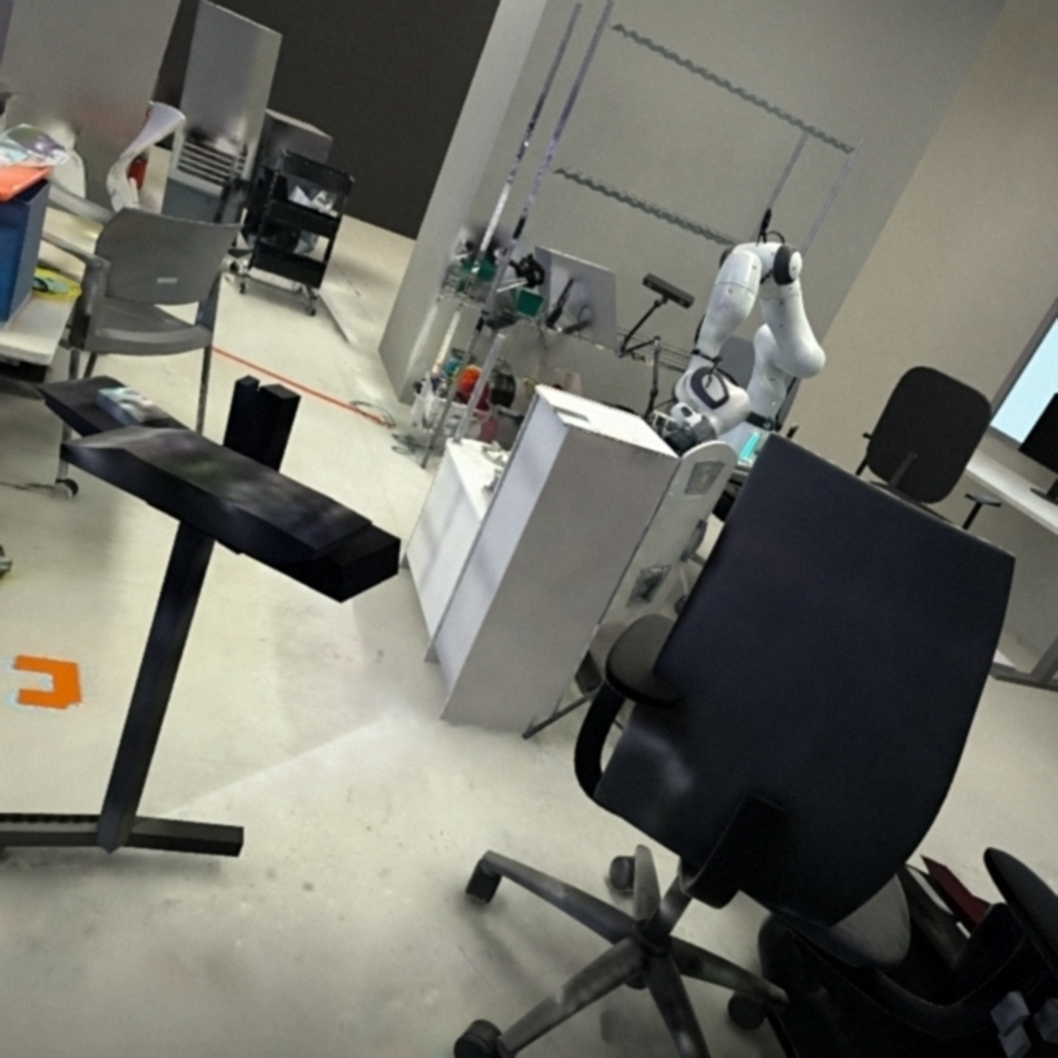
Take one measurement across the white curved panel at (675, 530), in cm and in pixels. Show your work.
Physical span ≈ 51.3 cm
Endpoints: (632, 618), (720, 441)
Span in the image = √((720 - 632)² + (618 - 441)²) = 198 px
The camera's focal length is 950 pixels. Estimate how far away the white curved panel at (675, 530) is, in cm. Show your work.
Depth = focal length × physical span / span in the image = 950 × 51.3 / 198 = 246.1 cm
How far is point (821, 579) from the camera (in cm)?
125.6
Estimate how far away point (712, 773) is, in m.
1.381
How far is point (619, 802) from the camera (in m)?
1.449
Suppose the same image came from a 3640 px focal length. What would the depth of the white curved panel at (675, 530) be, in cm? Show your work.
Depth = focal length × physical span / span in the image = 3640 × 51.3 / 198 = 943.1 cm
